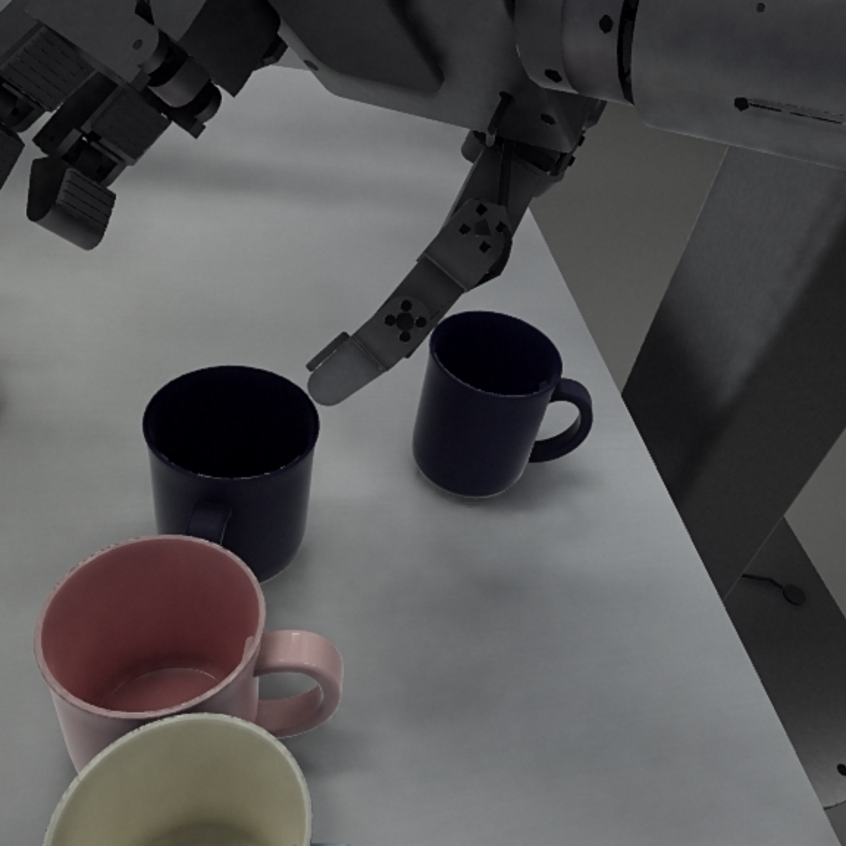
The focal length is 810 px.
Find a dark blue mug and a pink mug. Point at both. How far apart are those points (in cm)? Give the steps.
Dark blue mug: at (254, 492), depth ≈ 37.7 cm
Pink mug: at (129, 611), depth ≈ 35.7 cm
Difference in the image plane ≈ 7.0 cm
Depth difference = 37.7 - 35.7 = 2.0 cm
Total distance = √(difference in the image plane² + depth difference²) = √(7.0² + 2.0²) = 7.3 cm
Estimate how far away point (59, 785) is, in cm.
34.7
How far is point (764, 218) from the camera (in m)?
0.559
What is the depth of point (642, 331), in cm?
206.9
